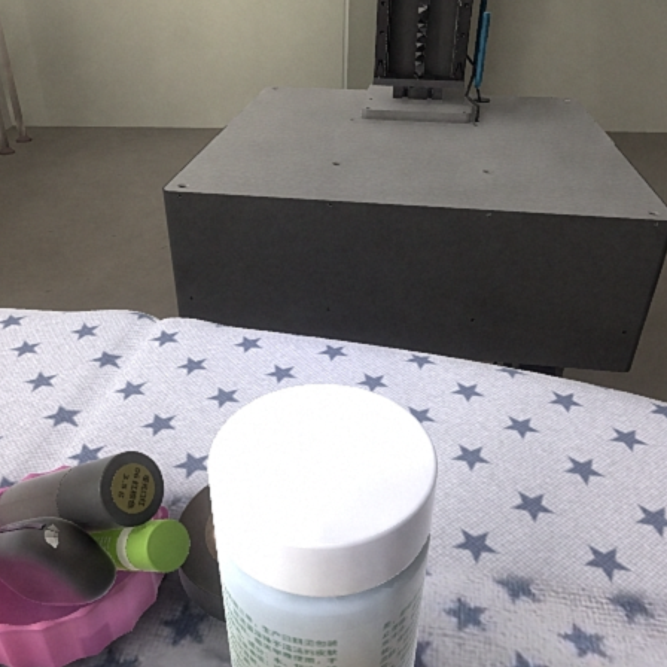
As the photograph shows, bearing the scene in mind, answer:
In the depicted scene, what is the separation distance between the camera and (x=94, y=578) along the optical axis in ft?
0.601

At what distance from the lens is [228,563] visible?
5.40 inches

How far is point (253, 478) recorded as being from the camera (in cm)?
13.2

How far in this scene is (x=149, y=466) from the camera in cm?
19.7

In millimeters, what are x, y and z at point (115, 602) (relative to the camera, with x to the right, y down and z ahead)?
(-68, 83, 201)

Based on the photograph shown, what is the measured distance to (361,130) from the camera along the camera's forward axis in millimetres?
942

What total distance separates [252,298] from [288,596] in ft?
2.177

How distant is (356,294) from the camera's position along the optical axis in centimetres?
75.9

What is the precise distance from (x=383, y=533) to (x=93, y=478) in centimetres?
10.2

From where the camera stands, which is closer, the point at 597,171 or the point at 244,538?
the point at 244,538

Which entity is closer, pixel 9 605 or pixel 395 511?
pixel 395 511

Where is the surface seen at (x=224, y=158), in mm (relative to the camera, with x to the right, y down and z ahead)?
(-140, -224, 821)

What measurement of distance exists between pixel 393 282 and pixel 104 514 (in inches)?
23.11

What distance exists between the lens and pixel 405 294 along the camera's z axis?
75.0cm

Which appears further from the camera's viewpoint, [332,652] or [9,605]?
[9,605]

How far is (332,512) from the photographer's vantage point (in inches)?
4.91

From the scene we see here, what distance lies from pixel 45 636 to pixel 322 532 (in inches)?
4.73
